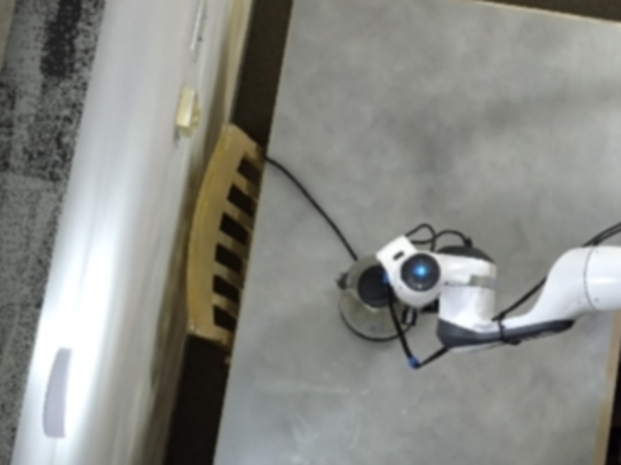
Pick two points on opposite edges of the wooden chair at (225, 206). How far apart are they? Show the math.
Physical size ≈ 41.5 cm
Edges: (203, 338), (239, 130)
Apparent size = √((239 - 203)² + (338 - 130)²) = 211 px
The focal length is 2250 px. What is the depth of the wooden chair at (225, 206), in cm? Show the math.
Distance from the camera = focal length · physical size / apparent size = 2250 · 41.5 / 211 = 442.5 cm
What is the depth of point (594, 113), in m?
4.56
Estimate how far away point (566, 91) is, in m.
4.56
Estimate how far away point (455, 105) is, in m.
4.54
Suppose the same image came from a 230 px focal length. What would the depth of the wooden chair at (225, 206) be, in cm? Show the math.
Distance from the camera = focal length · physical size / apparent size = 230 · 41.5 / 211 = 45.2 cm
